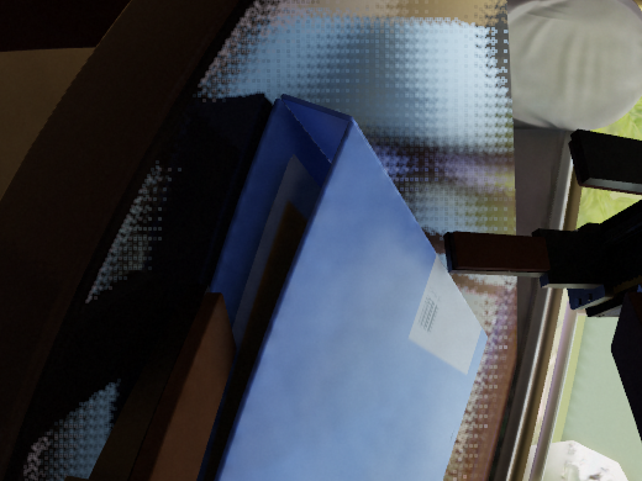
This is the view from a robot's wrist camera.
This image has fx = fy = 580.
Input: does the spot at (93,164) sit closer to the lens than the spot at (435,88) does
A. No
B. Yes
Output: B
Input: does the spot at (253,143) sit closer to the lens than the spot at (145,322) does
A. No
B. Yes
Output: A
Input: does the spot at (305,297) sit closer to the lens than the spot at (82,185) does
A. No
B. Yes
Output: A
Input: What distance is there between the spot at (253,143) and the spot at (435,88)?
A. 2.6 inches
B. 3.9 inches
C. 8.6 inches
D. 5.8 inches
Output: D
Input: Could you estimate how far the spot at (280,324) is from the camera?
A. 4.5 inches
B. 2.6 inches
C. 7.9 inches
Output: A
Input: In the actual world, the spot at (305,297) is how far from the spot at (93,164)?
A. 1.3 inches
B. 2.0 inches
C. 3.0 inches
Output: B
